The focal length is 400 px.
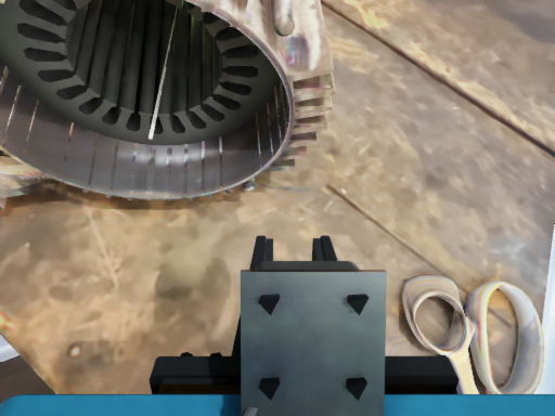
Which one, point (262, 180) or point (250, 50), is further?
point (262, 180)

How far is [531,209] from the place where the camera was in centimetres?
27.7

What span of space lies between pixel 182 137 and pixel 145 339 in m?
0.122

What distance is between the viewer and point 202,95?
22.9 centimetres

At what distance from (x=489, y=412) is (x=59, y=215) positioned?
25.5cm

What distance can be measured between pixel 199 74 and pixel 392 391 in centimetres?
19.7

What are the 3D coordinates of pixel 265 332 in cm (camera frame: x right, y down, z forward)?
(-0.2, 2.3, 7.4)

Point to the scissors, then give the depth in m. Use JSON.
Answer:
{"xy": [421, 290], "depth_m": 0.240}

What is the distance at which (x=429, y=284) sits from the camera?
0.796 feet

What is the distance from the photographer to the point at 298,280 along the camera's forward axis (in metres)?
0.073

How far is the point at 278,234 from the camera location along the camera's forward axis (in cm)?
25.9

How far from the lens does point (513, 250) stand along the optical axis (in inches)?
10.40

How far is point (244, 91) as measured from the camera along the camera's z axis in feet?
0.717

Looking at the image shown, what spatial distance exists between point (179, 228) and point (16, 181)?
93 millimetres

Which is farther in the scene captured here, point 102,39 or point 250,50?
point 102,39

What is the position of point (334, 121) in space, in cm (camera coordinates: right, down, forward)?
(4.2, -6.4, 29.5)

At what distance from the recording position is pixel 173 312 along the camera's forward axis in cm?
23.7
